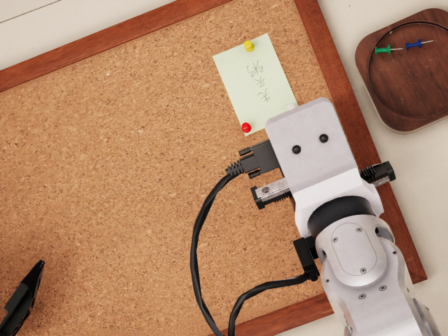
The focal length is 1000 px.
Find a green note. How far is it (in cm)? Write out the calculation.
Location: (270, 89)
Edge pixels: (228, 96), (284, 72)
Span in pixels = √((284 − 228)² + (96 − 72)²) = 61 px
True span ≈ 5.1 cm
Distance = focal length × true span / span in pixels = 1000 × 5.1 / 61 = 83.6 cm
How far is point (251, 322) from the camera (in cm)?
81.6
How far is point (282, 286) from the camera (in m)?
0.69
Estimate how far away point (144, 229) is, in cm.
84.3
